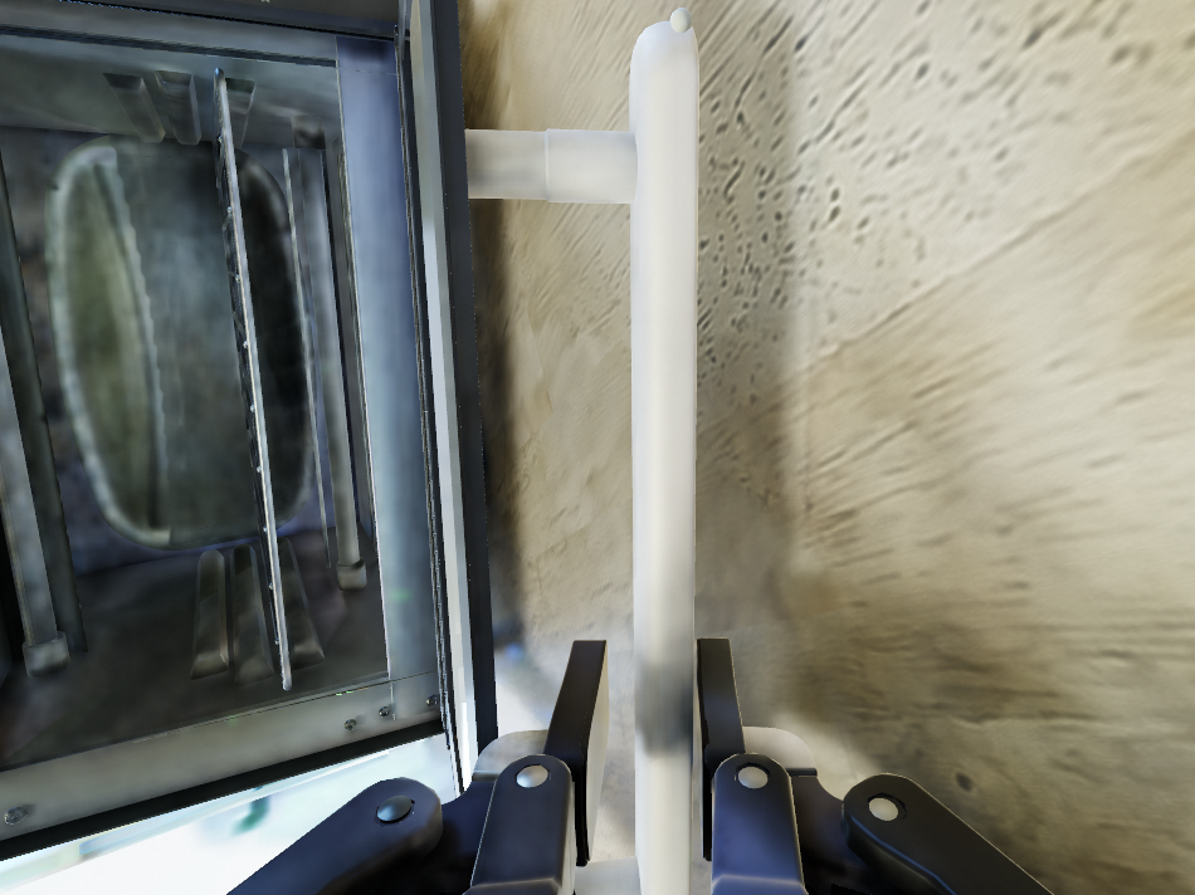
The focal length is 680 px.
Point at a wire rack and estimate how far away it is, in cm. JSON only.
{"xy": [267, 547], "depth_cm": 30.6}
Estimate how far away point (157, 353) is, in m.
0.42
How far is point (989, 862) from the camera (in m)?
0.09
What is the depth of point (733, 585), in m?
0.16
